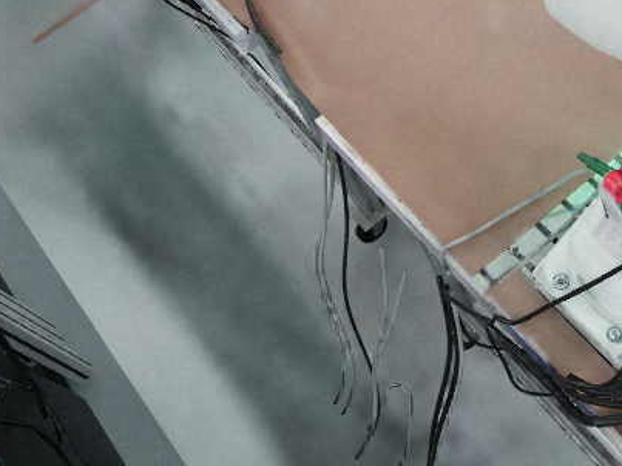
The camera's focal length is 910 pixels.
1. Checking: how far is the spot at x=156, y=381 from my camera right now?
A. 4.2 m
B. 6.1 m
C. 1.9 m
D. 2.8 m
C. 1.9 m
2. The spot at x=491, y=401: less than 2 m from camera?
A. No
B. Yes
B. Yes
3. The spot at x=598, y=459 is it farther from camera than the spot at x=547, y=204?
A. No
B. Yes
B. Yes
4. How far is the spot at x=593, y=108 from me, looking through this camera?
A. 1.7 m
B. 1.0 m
B. 1.0 m
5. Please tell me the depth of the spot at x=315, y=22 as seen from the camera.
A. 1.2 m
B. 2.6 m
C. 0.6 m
A. 1.2 m
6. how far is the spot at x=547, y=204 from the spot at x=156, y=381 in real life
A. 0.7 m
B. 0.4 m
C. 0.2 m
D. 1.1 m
D. 1.1 m
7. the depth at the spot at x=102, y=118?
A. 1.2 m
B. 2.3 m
B. 2.3 m
